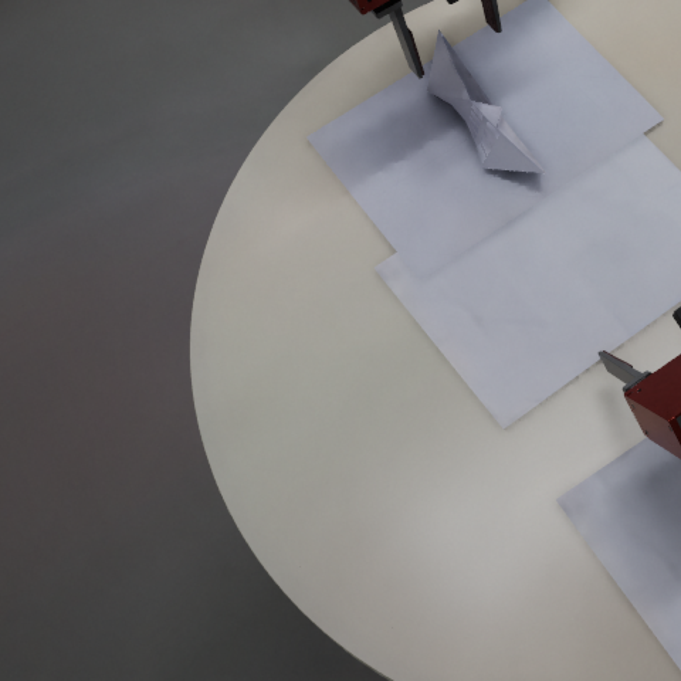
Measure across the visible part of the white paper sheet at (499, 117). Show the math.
Real size ≈ 28.8 cm
Edges: (363, 208), (598, 53)
Size in the image = √((598 − 363)² + (208 − 53)²) = 282 px
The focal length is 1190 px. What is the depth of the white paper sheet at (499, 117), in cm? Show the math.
Distance = focal length × real size / size in the image = 1190 × 28.8 / 282 = 121.5 cm
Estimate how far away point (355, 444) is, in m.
1.049
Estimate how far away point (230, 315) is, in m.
1.113
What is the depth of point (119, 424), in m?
1.826
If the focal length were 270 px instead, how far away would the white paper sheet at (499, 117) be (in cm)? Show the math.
Distance = focal length × real size / size in the image = 270 × 28.8 / 282 = 27.6 cm
